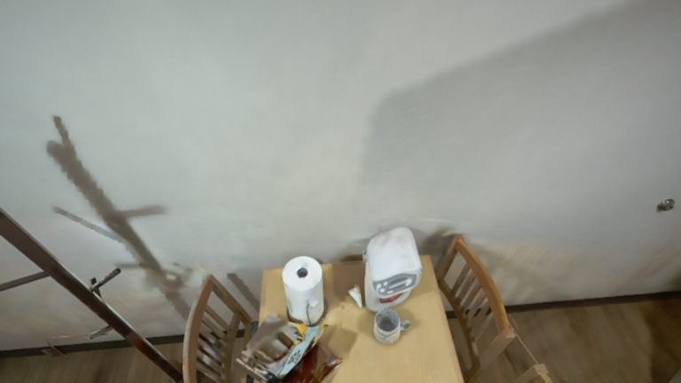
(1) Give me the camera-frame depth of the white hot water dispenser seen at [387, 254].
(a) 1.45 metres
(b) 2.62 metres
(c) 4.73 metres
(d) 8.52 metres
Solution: a
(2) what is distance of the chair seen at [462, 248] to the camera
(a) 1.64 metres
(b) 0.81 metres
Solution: a
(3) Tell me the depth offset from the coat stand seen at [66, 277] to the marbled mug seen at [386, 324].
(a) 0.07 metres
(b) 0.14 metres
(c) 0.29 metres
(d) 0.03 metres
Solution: c
